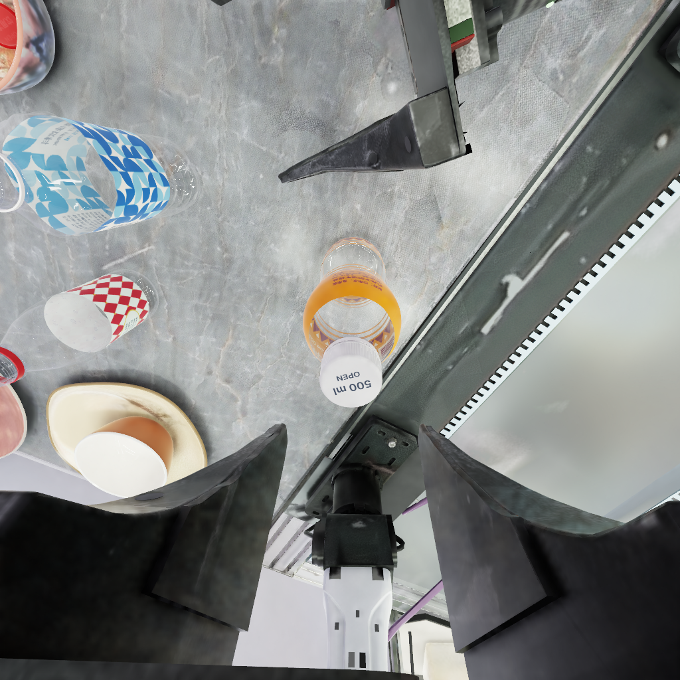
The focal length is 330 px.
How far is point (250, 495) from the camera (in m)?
0.097
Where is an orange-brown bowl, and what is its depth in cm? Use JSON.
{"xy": [119, 453], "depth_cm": 45.9}
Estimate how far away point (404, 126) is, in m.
0.118
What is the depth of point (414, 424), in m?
0.443
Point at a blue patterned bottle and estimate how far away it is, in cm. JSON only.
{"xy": [109, 191], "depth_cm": 19.7}
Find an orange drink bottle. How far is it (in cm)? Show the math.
Location: (358, 273)
Endpoints: (308, 299), (396, 300)
Size in pixels = sqrt((396 - 308)^2 + (300 - 299)^2) = 88 px
Actual size ≈ 5.4 cm
Distance = focal length * actual size / size in pixels = 330 * 5.4 / 88 = 20.3 cm
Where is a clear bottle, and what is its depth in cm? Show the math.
Location: (48, 341)
Endpoints: (60, 292), (86, 359)
Size in pixels = sqrt((86 - 60)^2 + (359 - 292)^2) = 72 px
Actual size ≈ 5.9 cm
Distance = focal length * actual size / size in pixels = 330 * 5.9 / 72 = 27.0 cm
